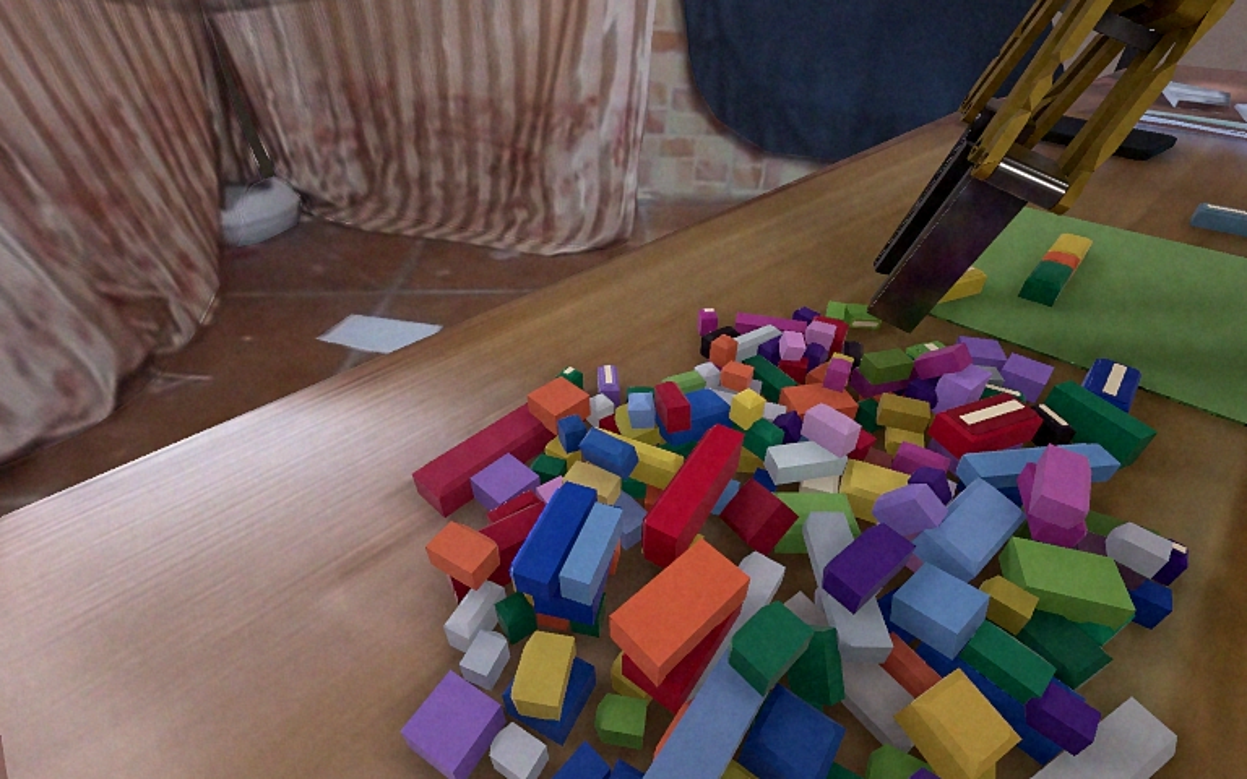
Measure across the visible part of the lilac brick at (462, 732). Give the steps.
True size: about 1.8 cm
Edge pixels: (422, 704), (485, 749)
Size in the image = sqrt((485 - 422)^2 + (749 - 704)^2) = 77 px
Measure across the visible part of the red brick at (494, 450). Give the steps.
True size: about 4.7 cm
Edge pixels: (423, 498), (540, 421)
Size in the image = sqrt((540 - 423)^2 + (498 - 421)^2) = 140 px
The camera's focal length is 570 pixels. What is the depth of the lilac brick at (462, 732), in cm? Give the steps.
Depth = focal length * true size / size in the image = 570 * 1.8 / 77 = 13.3 cm
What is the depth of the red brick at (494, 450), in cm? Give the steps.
Depth = focal length * true size / size in the image = 570 * 4.7 / 140 = 19.1 cm
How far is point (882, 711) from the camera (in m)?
0.133
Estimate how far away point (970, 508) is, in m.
0.164
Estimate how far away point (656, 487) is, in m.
0.187
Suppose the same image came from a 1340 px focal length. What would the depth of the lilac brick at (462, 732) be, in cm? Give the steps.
Depth = focal length * true size / size in the image = 1340 * 1.8 / 77 = 31.3 cm
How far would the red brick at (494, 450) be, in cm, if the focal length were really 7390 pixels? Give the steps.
Depth = focal length * true size / size in the image = 7390 * 4.7 / 140 = 248.1 cm
